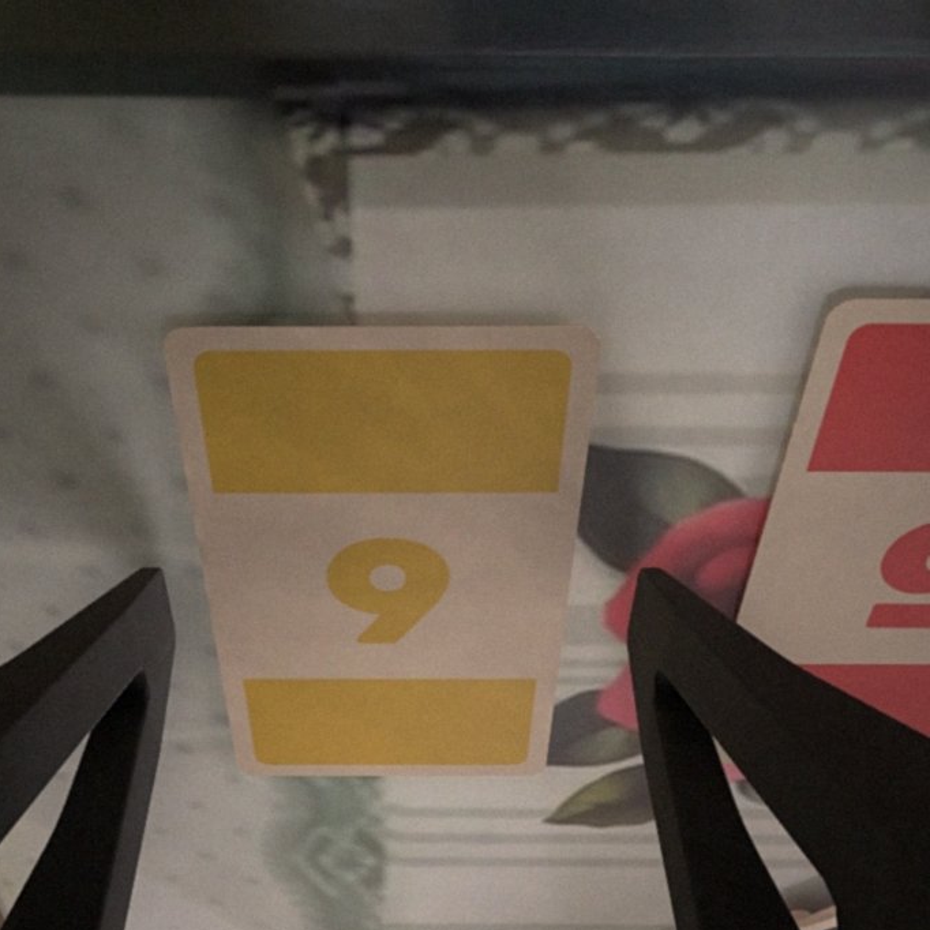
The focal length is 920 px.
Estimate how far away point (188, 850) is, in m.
0.18
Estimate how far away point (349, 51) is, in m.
0.10
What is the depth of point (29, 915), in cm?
10.7
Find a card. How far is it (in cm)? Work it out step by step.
Pixel: (321, 453)
Opposite edges: (199, 550), (574, 550)
Size in pixels = 574 − 199 = 375 px
True size ≈ 5.4 cm
Distance from the camera = focal length × true size / size in pixels = 920 × 5.4 / 375 = 13.2 cm
